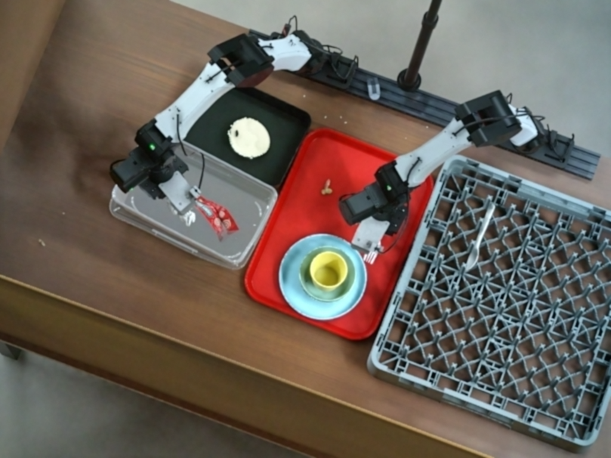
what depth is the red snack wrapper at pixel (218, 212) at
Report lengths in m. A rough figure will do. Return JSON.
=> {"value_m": 4.4}
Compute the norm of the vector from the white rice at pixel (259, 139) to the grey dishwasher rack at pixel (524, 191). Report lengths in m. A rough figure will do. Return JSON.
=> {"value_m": 0.6}
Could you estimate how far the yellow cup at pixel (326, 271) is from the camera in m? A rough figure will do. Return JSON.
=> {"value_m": 4.3}
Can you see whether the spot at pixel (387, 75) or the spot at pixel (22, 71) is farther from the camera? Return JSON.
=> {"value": "spot at pixel (387, 75)"}
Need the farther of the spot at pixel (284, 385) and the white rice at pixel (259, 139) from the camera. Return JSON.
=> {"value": "white rice at pixel (259, 139)"}
